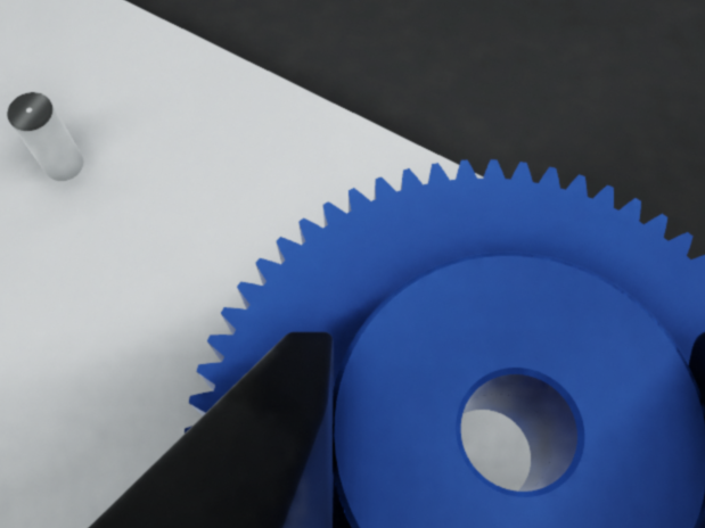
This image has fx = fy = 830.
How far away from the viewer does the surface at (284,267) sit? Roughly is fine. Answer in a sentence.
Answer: The surface at (284,267) appears at a camera distance of 9 centimeters.
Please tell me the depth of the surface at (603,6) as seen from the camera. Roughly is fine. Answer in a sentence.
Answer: The distance between the lens and the surface at (603,6) is 18 centimeters.
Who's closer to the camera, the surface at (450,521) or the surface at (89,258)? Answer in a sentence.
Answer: Between the surface at (89,258) and the surface at (450,521), the nearer to the camera turns out to be the surface at (450,521).
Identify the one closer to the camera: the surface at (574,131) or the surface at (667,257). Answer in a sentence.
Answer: Comparing how far the surface at (574,131) and the surface at (667,257) are from the camera, the nearer is the surface at (667,257).
